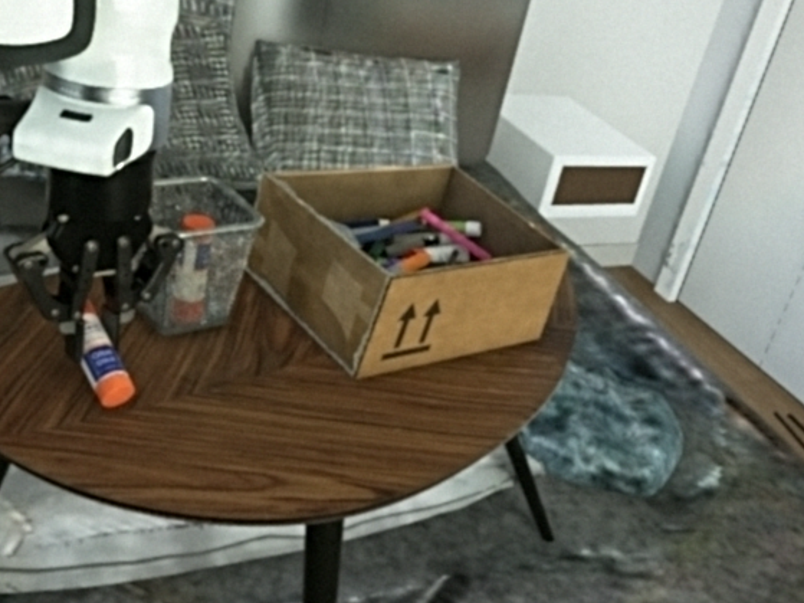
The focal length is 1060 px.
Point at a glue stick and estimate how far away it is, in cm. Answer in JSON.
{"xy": [114, 380], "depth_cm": 79.8}
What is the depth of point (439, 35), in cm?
252.2
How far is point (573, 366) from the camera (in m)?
1.903
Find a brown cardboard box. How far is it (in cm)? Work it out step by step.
Pixel: (307, 207)
Edges: (253, 277), (566, 264)
Apparent size = sqrt((566 - 253)**2 + (277 - 264)**2) = 313 px
Real size ~ 30.3 cm
Distance = focal length * real size / apparent size = 1060 * 30.3 / 313 = 102.6 cm
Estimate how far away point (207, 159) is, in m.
2.058
